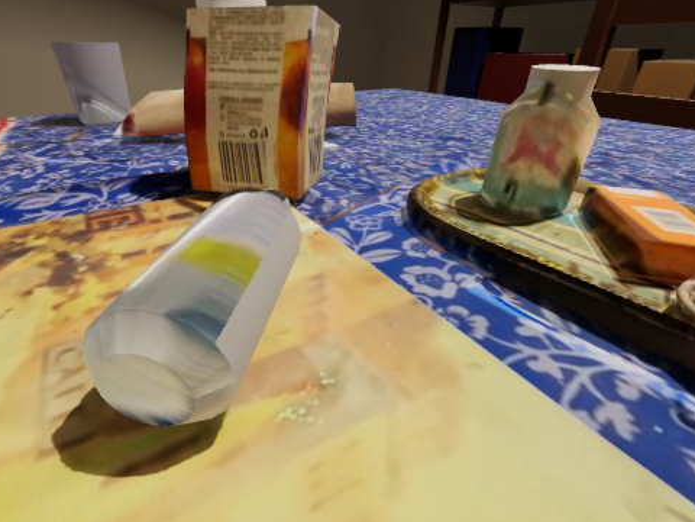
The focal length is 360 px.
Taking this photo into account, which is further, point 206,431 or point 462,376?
point 462,376

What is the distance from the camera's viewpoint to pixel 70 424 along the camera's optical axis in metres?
0.088

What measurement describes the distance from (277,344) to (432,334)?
0.174 feet

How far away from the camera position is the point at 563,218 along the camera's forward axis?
210 mm

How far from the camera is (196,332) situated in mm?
74

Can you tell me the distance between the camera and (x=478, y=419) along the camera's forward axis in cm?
10.2

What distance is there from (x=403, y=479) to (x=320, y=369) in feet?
0.121

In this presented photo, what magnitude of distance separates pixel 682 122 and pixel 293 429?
3.035 ft

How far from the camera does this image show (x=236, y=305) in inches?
3.40

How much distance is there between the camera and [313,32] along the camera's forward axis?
7.36 inches

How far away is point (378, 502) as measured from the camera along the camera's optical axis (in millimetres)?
82

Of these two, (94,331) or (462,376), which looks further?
(462,376)

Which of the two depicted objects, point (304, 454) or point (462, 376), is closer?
point (304, 454)

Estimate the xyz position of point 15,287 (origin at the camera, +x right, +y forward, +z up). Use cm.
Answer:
(-13.7, 13.3, -1.1)

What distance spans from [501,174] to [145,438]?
200 mm

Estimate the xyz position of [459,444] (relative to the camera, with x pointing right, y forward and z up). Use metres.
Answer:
(0.026, 0.095, -0.045)

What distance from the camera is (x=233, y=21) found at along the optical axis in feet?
0.610

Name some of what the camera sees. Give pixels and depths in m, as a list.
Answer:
- grey cup (81, 65): 0.374 m
- open food carton (272, 108): 0.195 m
- translucent plastic bottle (216, 299): 0.082 m
